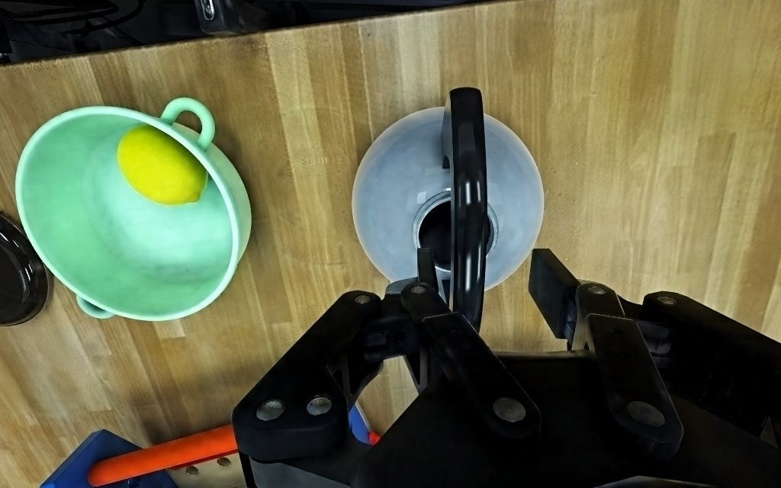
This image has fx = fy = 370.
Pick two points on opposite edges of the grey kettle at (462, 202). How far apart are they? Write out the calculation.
Physical span ~ 12.4 cm
Edge pixels: (371, 145), (533, 247)
Span in the image = sqrt((533 - 371)**2 + (247 - 145)**2) = 191 px
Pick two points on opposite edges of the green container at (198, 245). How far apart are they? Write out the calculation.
Physical span ~ 15.8 cm
Edge pixels: (22, 223), (249, 201)
Span in the image = sqrt((249 - 22)**2 + (223 - 201)**2) = 228 px
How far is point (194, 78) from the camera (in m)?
0.277
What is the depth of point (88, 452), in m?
0.339
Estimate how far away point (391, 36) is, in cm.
26.2
